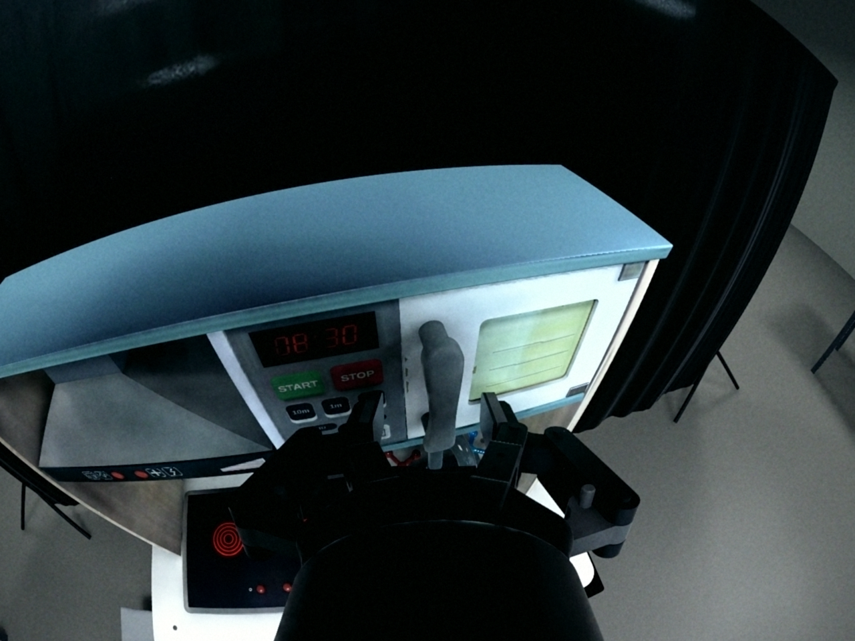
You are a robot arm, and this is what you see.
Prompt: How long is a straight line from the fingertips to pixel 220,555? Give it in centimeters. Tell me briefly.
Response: approx 42.7 cm

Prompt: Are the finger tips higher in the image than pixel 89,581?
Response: Yes.

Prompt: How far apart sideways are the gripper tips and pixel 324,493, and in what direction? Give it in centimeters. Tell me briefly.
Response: 14.3 cm left, roughly.

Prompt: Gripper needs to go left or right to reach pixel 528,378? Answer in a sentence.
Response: For pixel 528,378, it's right.

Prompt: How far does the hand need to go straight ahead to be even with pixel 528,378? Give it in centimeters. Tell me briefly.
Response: About 5.1 cm.

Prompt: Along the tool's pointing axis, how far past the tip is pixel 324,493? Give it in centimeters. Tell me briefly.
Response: About 21.3 cm.

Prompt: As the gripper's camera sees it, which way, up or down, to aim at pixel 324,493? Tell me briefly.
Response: Down.

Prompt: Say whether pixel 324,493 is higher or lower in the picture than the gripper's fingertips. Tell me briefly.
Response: Pixel 324,493 is lower in the picture.

